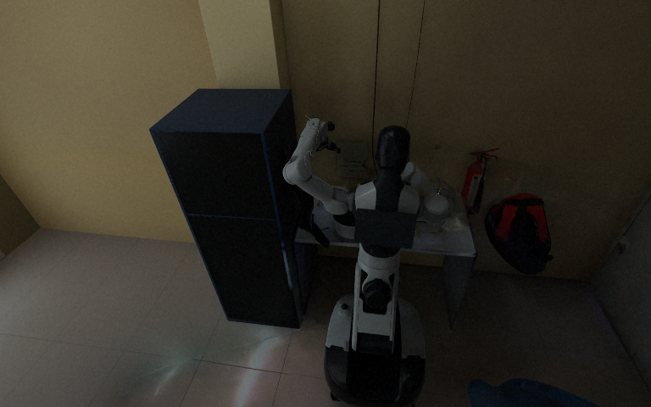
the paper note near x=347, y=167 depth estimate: 2.51 m.
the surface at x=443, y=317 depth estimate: 2.58 m.
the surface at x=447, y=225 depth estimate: 2.18 m.
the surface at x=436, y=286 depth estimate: 2.81 m.
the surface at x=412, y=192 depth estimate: 1.59 m.
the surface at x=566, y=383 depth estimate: 2.17 m.
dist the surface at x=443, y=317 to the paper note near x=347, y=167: 1.36 m.
